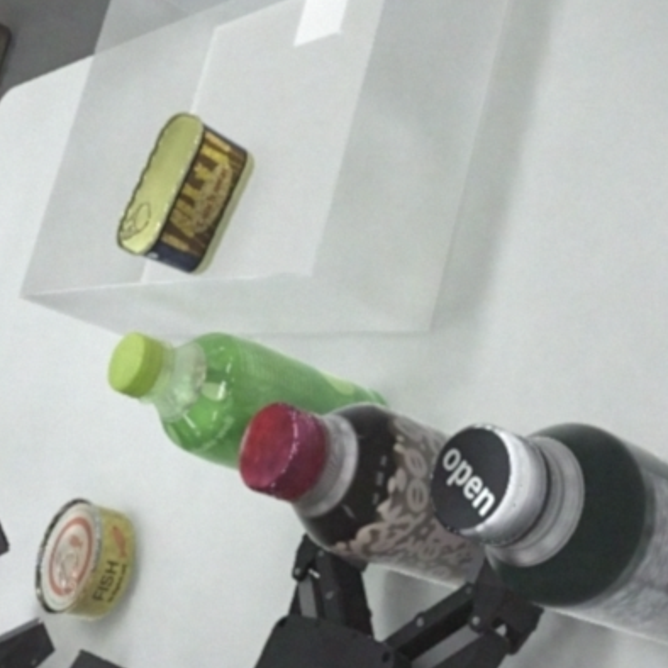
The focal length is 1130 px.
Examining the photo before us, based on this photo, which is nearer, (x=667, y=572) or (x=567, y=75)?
(x=667, y=572)

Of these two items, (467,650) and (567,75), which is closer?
(467,650)

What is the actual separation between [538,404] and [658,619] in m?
0.152

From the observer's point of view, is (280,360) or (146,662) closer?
(280,360)

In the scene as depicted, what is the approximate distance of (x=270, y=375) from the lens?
542 millimetres

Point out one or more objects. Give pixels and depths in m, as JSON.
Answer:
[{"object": "round can", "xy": [78, 539], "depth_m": 0.747}, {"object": "dark bottle", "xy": [665, 536], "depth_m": 0.377}, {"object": "rectangular can", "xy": [187, 155], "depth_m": 0.759}]

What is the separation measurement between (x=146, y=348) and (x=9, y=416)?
0.483m

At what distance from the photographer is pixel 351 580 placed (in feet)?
1.740

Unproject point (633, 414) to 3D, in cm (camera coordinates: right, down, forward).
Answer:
(13.0, 3.5, 49.2)

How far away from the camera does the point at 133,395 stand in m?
0.523

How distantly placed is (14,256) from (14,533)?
0.978ft

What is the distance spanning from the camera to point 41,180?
1076mm

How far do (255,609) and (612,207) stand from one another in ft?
0.963

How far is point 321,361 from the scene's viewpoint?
26.19 inches

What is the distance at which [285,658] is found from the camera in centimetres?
48.5

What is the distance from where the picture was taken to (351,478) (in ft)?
1.477

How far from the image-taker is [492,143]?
2.030ft

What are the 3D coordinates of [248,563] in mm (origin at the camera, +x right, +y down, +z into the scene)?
(-50, 133, 652)
